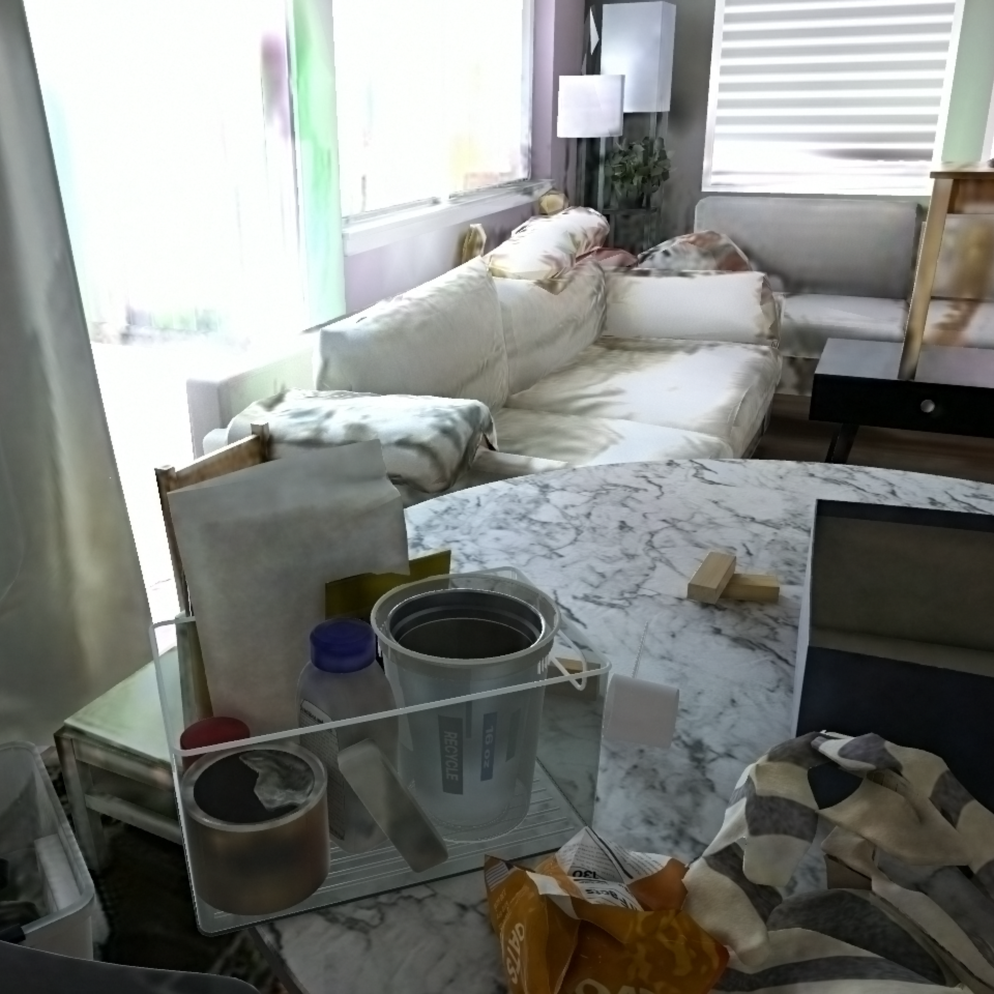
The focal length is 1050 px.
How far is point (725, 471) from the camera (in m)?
1.28
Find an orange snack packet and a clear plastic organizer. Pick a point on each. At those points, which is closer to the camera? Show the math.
Orange snack packet: pixel (554, 934), depth ~ 49.9 cm
Clear plastic organizer: pixel (408, 797), depth ~ 59.3 cm
Depths: 49.9 < 59.3
Answer: orange snack packet
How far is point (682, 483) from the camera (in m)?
1.25
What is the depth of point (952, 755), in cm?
62.8
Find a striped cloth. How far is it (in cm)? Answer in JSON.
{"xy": [947, 826], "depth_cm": 54.5}
